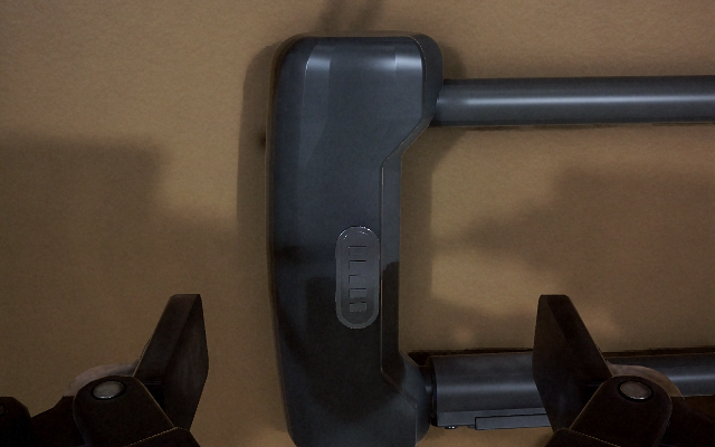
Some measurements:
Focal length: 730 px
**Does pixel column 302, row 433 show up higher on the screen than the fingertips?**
No.

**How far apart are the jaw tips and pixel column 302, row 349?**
5.4 centimetres.

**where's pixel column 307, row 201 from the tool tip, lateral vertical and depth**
Left: 1.6 centimetres, then up: 1.6 centimetres, then forward: 4.0 centimetres.

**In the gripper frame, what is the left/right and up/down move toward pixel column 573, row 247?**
Right: 7.3 centimetres, then down: 1.3 centimetres.

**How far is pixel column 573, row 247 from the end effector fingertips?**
10.5 centimetres.

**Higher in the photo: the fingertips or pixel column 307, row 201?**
Pixel column 307, row 201.

